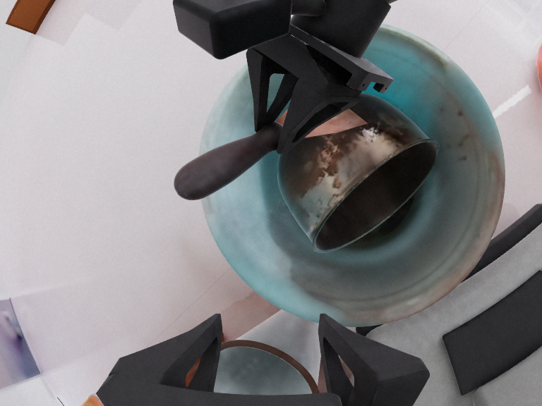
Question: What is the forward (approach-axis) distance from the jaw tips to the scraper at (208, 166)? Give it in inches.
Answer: ~3 inches

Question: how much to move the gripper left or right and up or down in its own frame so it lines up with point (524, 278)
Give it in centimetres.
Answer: 39 centimetres right, 7 centimetres down

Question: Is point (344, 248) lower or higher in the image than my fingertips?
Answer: Higher

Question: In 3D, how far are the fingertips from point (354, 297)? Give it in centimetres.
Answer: ~19 centimetres

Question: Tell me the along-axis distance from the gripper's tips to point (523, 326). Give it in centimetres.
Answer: ~6 centimetres

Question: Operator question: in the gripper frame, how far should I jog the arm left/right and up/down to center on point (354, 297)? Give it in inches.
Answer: 4 inches right, 3 inches down

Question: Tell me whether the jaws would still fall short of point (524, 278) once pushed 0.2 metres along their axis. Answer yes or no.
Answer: No

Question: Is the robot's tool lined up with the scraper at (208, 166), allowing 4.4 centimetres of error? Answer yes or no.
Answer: No

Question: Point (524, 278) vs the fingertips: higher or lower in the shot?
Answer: Higher

